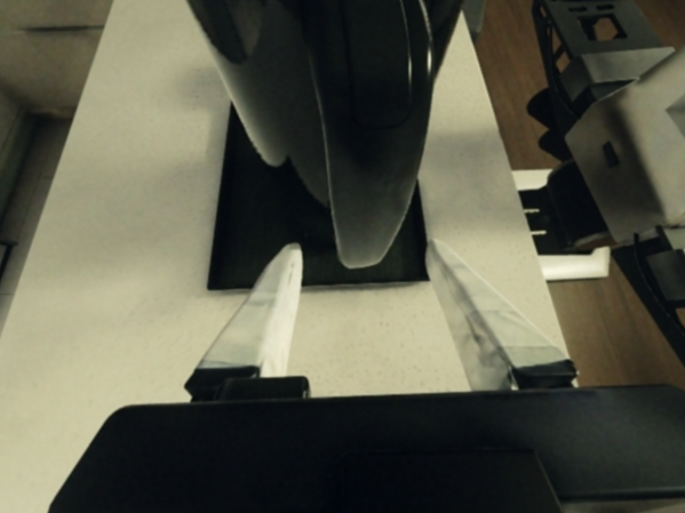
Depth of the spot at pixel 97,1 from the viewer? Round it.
About 94 cm.

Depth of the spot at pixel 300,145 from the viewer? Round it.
About 14 cm.

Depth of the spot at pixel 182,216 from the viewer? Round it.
About 31 cm.

